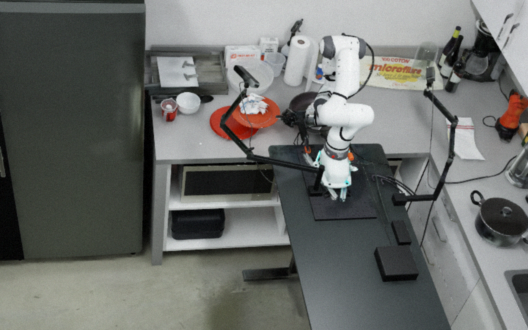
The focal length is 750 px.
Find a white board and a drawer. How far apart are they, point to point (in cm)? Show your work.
White board: at (174, 77), depth ≈ 413.3 cm
Drawer: at (452, 281), depth ≈ 397.8 cm
Difference across the image ≈ 184.8 cm
Depth difference = 413.3 − 397.8 = 15.5 cm
Distance = √(difference across the image² + depth difference²) = √(184.8² + 15.5²) = 185.4 cm
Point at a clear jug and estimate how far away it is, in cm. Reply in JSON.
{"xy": [167, 101], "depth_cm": 398.8}
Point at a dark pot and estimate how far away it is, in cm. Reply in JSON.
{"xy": [482, 229], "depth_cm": 370.0}
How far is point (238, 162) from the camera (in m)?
4.02
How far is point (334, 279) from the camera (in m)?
3.28
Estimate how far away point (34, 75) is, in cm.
335.7
